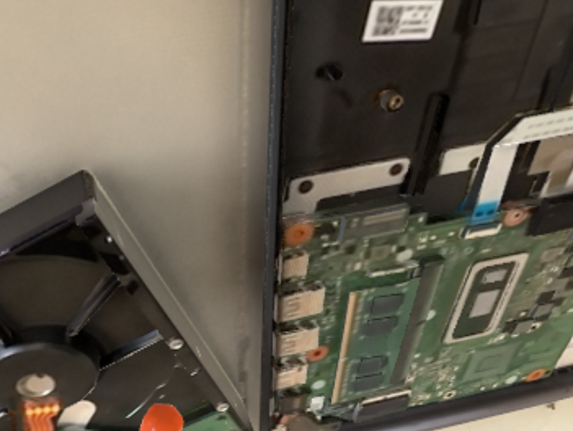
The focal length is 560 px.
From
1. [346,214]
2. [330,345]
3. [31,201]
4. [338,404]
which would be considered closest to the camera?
[31,201]

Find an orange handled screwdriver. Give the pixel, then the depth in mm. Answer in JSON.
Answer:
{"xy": [167, 420], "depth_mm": 146}

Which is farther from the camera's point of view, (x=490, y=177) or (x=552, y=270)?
(x=552, y=270)

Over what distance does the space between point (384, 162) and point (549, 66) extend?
0.174ft

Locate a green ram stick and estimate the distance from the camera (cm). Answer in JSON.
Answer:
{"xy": [384, 304], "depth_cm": 21.8}

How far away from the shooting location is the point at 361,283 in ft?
0.697

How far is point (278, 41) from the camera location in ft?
0.500

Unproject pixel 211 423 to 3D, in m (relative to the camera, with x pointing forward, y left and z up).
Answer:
(0.214, 0.030, -0.083)

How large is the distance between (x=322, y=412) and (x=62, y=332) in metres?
0.137

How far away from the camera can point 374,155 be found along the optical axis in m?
0.186

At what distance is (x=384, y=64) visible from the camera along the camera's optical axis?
0.169m

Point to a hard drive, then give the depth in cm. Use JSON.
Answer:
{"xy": [17, 324], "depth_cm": 15.9}

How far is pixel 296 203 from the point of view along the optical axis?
7.27 inches

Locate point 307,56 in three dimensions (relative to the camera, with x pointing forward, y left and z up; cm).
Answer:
(15.8, -0.4, 4.1)

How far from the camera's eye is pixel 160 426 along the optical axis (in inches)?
5.66

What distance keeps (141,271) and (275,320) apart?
0.198 feet

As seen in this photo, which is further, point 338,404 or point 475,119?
point 338,404

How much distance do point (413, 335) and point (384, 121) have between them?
0.098 m

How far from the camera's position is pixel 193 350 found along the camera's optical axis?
0.612ft

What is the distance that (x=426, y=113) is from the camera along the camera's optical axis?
184 mm
